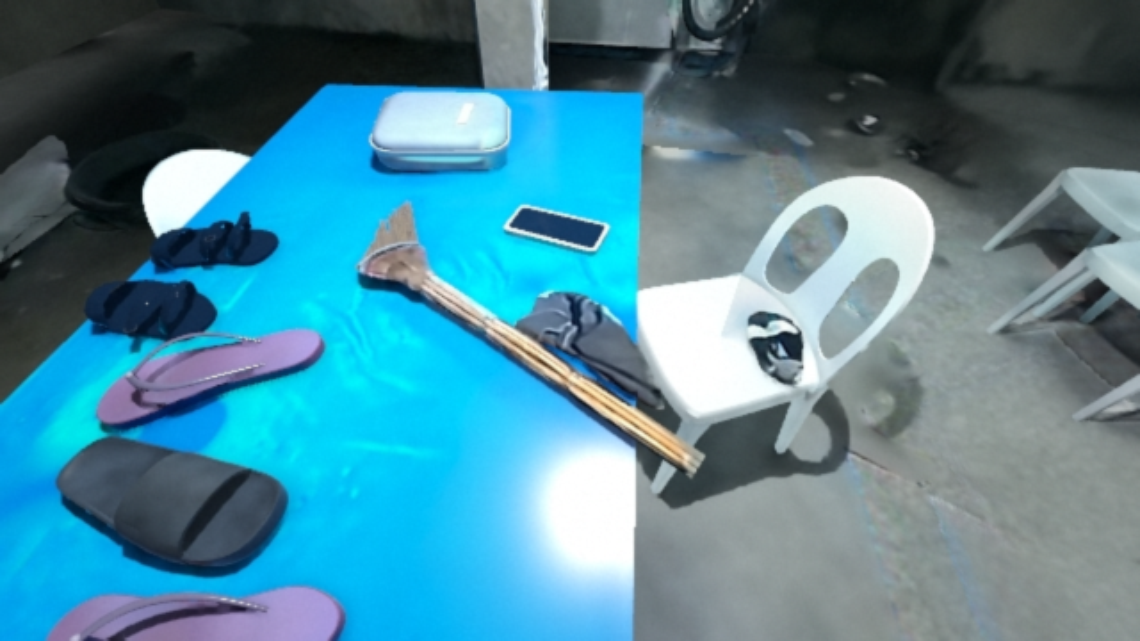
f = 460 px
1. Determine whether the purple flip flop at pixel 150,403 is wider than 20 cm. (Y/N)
N
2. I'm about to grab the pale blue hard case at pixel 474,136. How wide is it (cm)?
about 26.5 cm
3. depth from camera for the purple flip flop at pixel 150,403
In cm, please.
about 56.5 cm
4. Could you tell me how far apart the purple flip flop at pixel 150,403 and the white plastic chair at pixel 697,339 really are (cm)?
about 100.9 cm
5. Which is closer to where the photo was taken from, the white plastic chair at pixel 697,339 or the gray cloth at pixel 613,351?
the gray cloth
